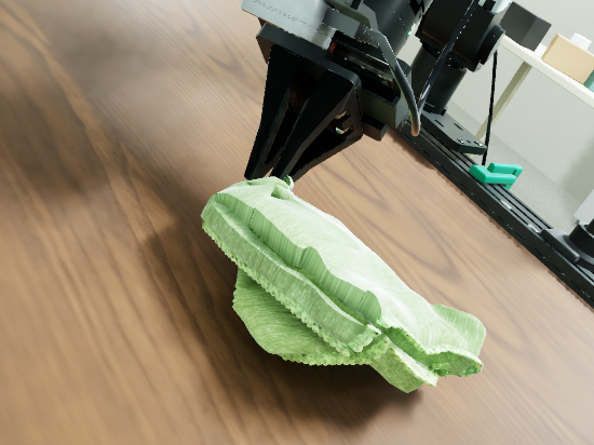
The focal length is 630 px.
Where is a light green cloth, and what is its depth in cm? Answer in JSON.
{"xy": [351, 297], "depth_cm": 30.5}
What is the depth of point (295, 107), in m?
0.414
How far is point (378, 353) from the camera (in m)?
0.295
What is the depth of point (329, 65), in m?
0.371
